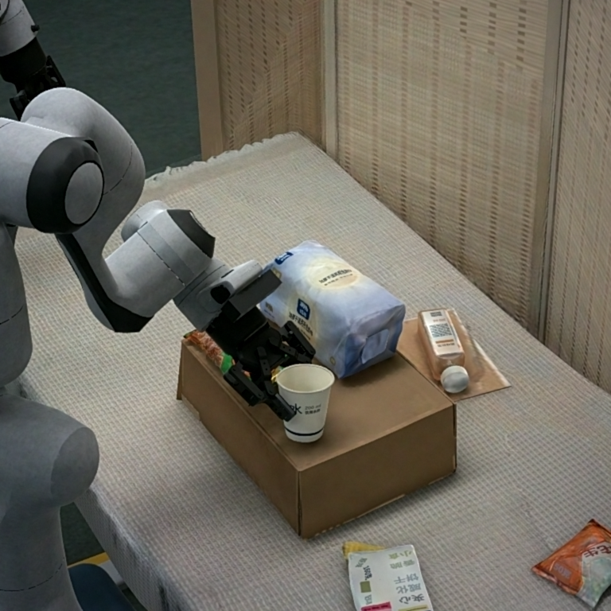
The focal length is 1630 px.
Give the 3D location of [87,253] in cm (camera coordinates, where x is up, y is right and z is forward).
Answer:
(6.3, -26.2, 196.8)

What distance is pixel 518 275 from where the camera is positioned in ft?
9.49

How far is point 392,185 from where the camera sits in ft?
9.83

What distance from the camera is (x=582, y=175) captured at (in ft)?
8.38

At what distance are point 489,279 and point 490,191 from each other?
0.609 feet

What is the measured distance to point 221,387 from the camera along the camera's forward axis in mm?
2327

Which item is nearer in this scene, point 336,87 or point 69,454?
point 69,454

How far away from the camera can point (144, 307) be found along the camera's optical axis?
2.09m

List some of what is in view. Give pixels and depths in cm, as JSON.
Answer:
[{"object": "orange snack bag", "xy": [571, 565], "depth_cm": 214.5}, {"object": "brown drink bottle", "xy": [443, 340], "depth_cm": 250.4}, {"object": "white paper cup", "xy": [294, 381], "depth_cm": 221.3}]

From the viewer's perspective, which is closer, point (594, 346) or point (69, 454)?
point (69, 454)

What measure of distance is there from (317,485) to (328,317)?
24.7cm

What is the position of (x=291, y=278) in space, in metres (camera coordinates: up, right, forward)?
(0.038, -0.020, 2.355)

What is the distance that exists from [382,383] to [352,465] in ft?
0.50

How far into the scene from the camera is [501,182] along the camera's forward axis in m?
2.81

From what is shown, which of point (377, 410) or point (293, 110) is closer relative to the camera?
point (377, 410)

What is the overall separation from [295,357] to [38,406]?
0.46 meters

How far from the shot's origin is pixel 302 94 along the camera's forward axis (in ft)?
10.13

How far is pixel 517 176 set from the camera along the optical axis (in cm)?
278.2
